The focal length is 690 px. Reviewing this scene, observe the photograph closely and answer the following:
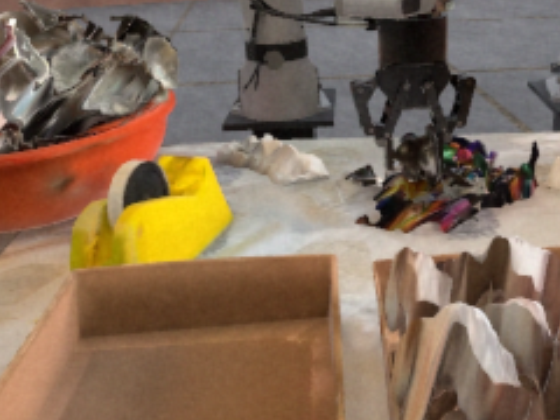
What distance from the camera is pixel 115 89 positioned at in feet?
3.045

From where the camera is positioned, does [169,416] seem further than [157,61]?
No

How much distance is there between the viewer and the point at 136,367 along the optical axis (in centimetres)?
63.0

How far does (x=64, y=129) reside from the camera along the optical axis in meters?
0.879

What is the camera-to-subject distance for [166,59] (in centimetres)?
96.5

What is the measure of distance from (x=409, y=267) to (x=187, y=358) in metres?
0.224

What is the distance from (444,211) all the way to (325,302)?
20.8cm

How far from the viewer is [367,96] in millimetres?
730

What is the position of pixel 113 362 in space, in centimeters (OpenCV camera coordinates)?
(-14.1, 13.2, 64.0)

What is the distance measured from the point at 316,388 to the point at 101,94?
521mm

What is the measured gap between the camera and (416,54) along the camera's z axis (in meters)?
0.691

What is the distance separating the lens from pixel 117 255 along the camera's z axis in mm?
712

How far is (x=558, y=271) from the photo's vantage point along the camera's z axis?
51.2 centimetres

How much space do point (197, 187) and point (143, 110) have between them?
17.6 cm

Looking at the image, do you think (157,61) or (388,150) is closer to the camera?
(388,150)

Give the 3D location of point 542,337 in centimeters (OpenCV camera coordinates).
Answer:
(18.0, 8.8, 45.7)

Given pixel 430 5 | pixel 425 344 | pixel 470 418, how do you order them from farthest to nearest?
pixel 430 5
pixel 425 344
pixel 470 418

